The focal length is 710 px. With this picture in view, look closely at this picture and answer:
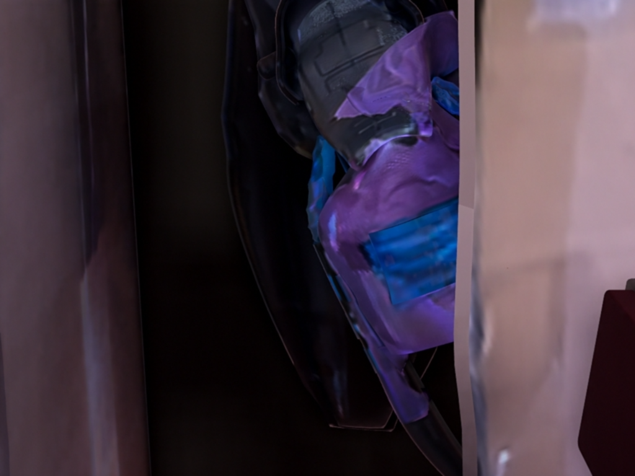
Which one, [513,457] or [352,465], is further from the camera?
[352,465]

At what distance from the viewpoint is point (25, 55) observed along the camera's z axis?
16.1cm

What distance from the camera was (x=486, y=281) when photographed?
0.332ft

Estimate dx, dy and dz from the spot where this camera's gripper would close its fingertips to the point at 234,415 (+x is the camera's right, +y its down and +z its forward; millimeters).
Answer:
(-19, 51, 181)

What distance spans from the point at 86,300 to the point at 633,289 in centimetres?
15.8

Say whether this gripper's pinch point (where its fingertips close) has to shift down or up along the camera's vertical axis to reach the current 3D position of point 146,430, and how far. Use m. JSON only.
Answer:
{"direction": "down", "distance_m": 0.057}

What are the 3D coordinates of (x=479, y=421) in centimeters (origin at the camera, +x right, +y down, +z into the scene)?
(2.3, 2.7, 10.3)

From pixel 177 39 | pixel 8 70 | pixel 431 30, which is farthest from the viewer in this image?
pixel 177 39

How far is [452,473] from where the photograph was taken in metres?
0.21

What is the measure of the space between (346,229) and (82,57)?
0.295ft

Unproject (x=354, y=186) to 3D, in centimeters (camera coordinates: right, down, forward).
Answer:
(0.9, -1.2, 17.3)

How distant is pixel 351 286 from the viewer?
19.4 cm

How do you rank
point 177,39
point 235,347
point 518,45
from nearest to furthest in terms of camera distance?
1. point 518,45
2. point 177,39
3. point 235,347

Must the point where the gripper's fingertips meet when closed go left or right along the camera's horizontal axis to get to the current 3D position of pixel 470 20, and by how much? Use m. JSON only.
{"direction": "right", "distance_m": 0.033}

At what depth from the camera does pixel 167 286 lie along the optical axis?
0.849ft

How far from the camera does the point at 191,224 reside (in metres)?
0.25

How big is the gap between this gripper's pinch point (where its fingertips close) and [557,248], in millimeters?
53

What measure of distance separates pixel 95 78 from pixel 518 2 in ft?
0.49

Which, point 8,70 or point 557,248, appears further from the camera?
point 8,70

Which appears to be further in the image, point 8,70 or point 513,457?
point 8,70

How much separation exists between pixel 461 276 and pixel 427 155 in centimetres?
6.8

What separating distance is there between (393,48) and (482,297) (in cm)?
9.9

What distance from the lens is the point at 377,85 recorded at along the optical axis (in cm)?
17.5

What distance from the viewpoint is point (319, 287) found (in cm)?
22.6

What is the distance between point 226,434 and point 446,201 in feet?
0.48

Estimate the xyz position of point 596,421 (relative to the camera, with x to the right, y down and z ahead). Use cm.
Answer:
(3.4, 2.2, 8.6)

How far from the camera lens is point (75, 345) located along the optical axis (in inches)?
7.61
